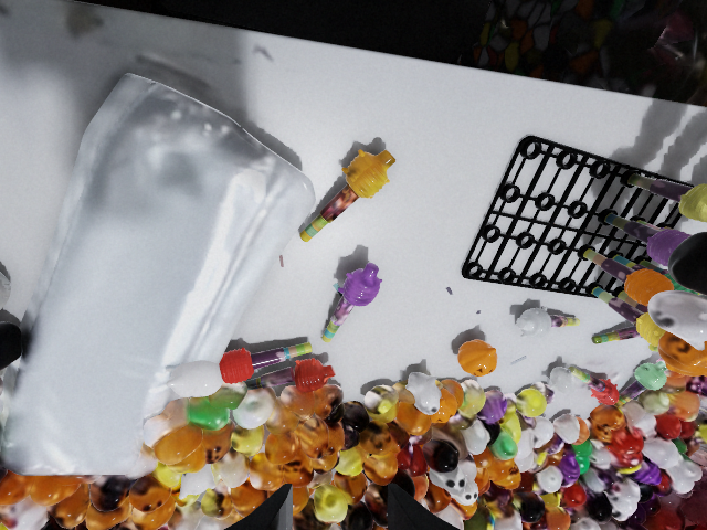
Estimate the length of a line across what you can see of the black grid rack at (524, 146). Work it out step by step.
Physical size ~ 13.1 cm
Opposite edges: (558, 292), (600, 155)
Apparent size = sqrt((600 - 558)**2 + (292 - 155)**2) = 143 px
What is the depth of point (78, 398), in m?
0.29
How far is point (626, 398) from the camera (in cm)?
47.7
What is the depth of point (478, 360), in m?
0.36
